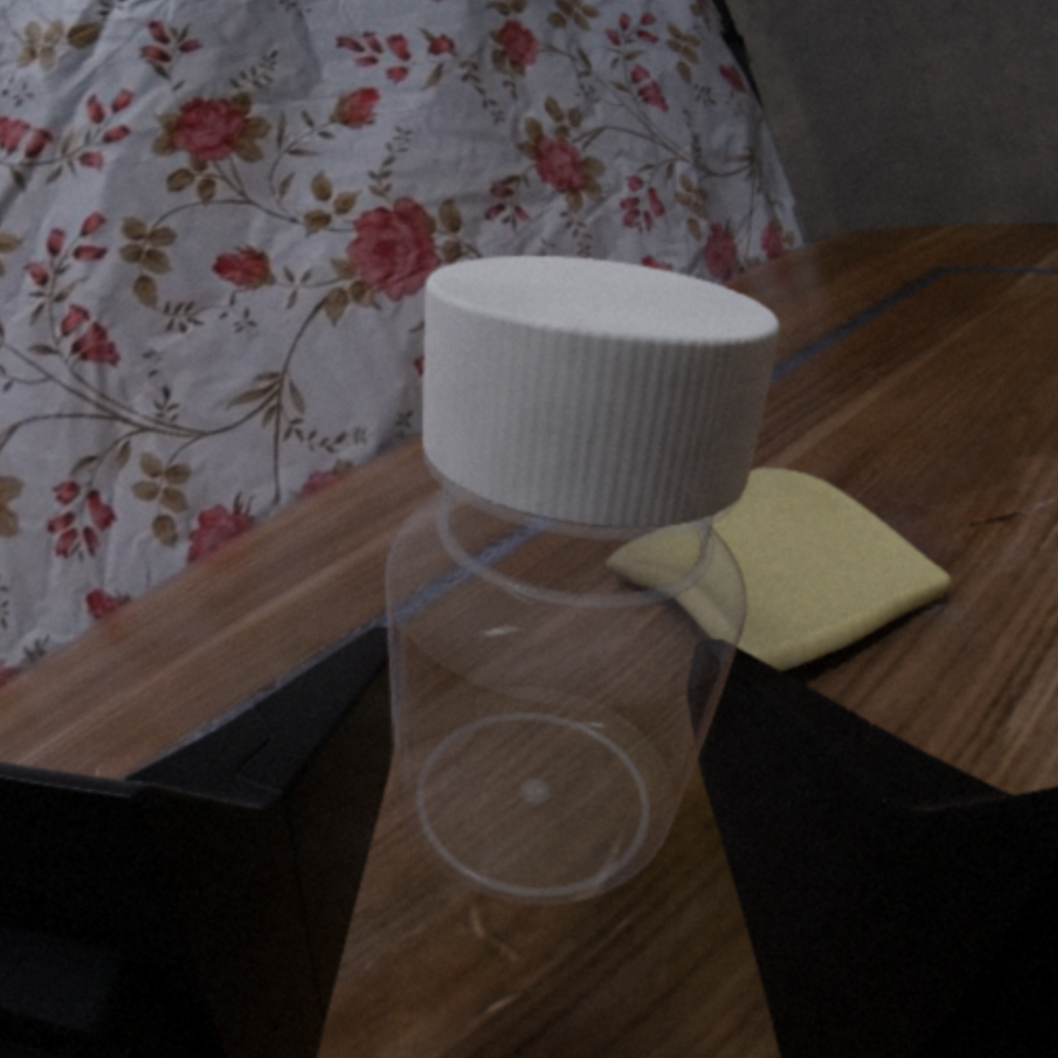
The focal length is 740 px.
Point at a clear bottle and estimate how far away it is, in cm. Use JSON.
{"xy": [513, 642], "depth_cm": 7.4}
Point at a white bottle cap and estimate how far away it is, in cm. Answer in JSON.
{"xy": [563, 369], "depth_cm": 5.9}
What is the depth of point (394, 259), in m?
0.559
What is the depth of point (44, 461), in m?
0.482
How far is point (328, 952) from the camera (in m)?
0.076
